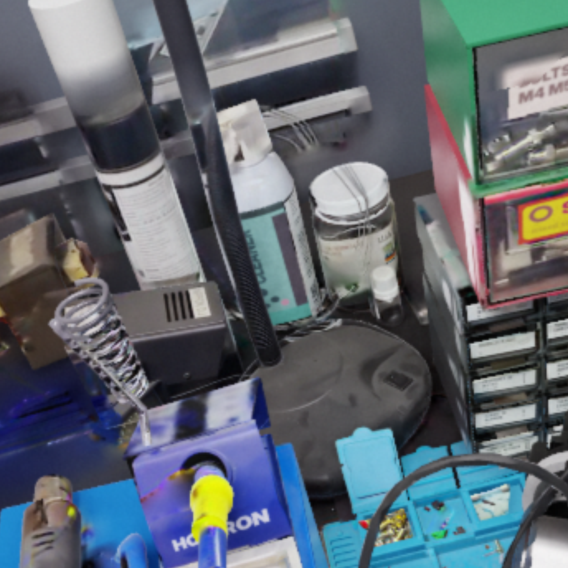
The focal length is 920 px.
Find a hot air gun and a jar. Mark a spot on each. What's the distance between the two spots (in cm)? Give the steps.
Hot air gun: pixel (53, 557), depth ≈ 51.0 cm
Jar: pixel (357, 194), depth ≈ 79.1 cm
Offset across the image ≈ 32.8 cm
Depth offset = 79.1 − 51.0 = 28.1 cm
Distance = √(offset across the image² + depth offset²) = √(32.8² + 28.1²) = 43.2 cm
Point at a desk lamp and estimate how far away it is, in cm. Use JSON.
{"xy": [332, 400], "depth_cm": 73.8}
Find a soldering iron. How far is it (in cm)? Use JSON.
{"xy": [217, 492], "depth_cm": 45.3}
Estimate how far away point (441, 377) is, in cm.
75.3
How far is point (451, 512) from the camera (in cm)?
67.4
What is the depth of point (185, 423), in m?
0.506
